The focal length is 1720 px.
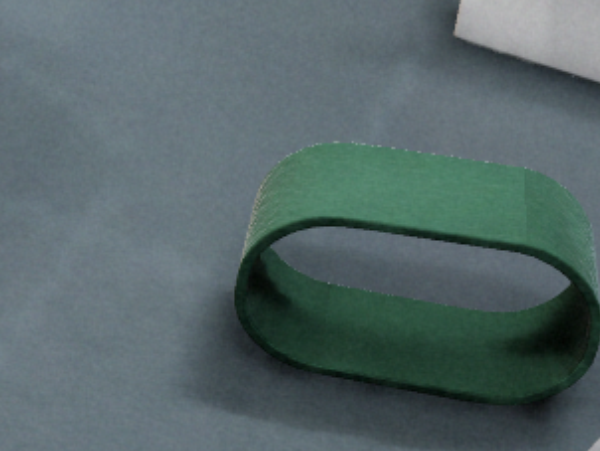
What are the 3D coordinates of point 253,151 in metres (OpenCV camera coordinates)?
(-0.008, -0.013, 0.302)

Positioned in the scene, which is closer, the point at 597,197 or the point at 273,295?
the point at 273,295

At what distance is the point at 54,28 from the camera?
1.090 ft

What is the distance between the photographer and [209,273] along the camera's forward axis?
0.878 feet

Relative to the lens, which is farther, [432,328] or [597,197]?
[597,197]

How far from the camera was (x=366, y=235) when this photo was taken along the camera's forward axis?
284mm

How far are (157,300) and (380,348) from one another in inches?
1.35

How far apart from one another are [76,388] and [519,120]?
0.401ft

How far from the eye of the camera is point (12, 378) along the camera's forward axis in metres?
0.238

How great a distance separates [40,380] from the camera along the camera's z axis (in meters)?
0.239

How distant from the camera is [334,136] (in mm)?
311

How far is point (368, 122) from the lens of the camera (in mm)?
318

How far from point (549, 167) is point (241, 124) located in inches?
2.22

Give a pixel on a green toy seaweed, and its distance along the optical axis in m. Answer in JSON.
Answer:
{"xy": [412, 179], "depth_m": 0.245}

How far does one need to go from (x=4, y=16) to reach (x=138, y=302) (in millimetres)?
98

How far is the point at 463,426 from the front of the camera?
0.801ft

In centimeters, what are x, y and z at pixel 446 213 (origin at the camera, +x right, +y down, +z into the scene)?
(2.0, -0.2, 23.8)
